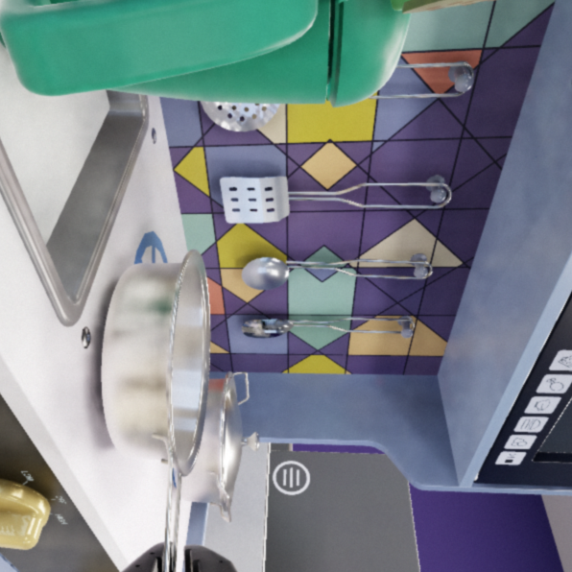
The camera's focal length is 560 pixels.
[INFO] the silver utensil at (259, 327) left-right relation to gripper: right
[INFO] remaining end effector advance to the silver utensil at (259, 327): 10 in
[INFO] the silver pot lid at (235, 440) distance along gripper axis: 7 in
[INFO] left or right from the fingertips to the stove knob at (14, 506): left
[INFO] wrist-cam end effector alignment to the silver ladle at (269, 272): right by 1 in, up by 4 in
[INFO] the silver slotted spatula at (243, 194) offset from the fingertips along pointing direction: 7 in
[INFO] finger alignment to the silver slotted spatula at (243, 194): right by 1 in, up by 6 in
